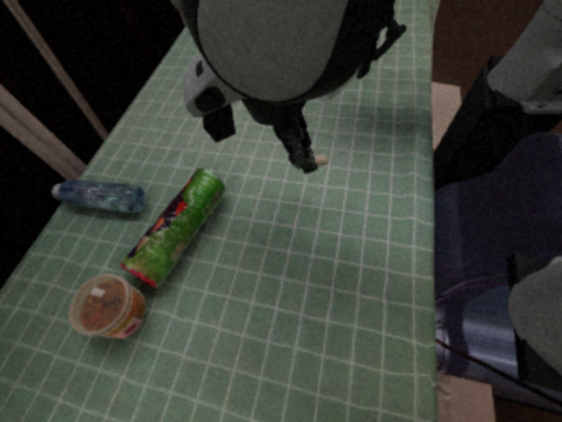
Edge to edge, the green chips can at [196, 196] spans 6 centimeters.
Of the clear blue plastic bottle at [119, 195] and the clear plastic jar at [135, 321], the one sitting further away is the clear blue plastic bottle.
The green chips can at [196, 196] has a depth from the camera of 48 centimeters.
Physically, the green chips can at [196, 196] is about 20 centimeters in length.
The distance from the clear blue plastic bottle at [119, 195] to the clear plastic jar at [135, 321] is 23 centimeters.
